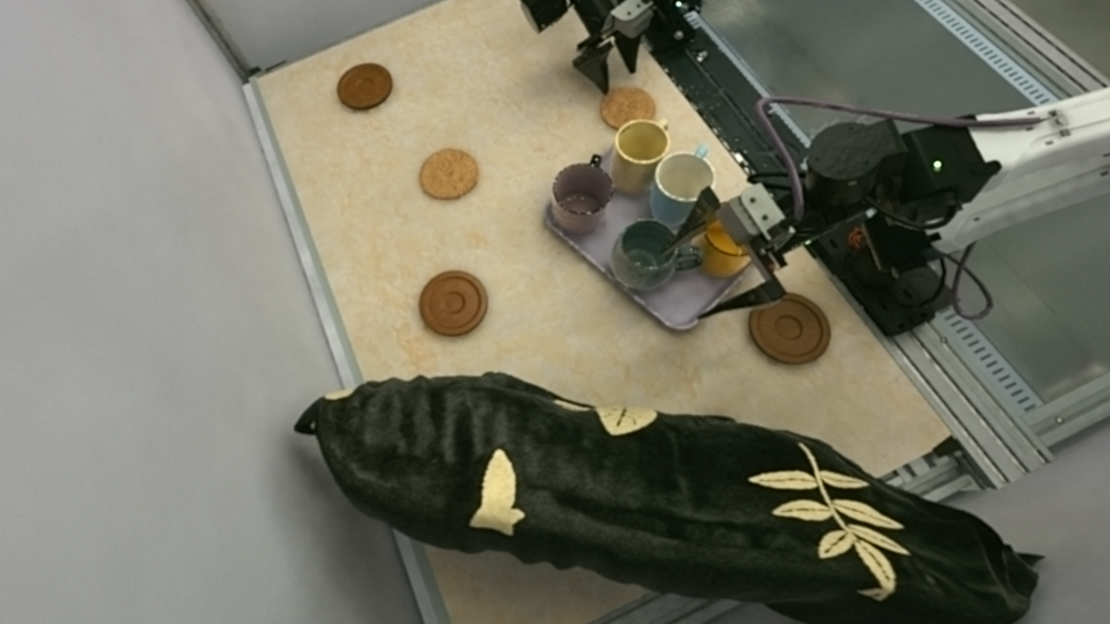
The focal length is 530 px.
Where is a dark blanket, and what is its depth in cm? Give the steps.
Pixel: (389, 463)
Opposite edges: (296, 423), (1038, 576)
Span in the image = √((1038 - 296)² + (576 - 423)²) = 758 px
Physical span ≈ 62.1 cm
Distance from the camera = focal length × physical span / span in the image = 530 × 62.1 / 758 = 43.4 cm
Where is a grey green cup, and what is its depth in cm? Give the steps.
Pixel: (646, 270)
Opposite edges: (638, 219), (666, 279)
Span in the image = √((666 - 638)² + (279 - 219)²) = 66 px
Physical span ≈ 9.7 cm
Distance from the camera = focal length × physical span / span in the image = 530 × 9.7 / 66 = 77.9 cm
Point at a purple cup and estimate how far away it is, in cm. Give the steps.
Pixel: (590, 188)
Opposite edges: (582, 163), (582, 236)
Span in the image = 236 - 163 = 73 px
Physical span ≈ 11.4 cm
Distance from the camera = focal length × physical span / span in the image = 530 × 11.4 / 73 = 82.8 cm
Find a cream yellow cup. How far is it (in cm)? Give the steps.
Pixel: (636, 140)
Opposite edges: (631, 195), (646, 120)
Span in the image = √((646 - 631)² + (195 - 120)²) = 76 px
Physical span ≈ 11.9 cm
Distance from the camera = focal length × physical span / span in the image = 530 × 11.9 / 76 = 83.0 cm
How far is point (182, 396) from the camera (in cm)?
38.7
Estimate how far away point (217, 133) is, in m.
0.771
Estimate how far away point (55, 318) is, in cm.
29.8
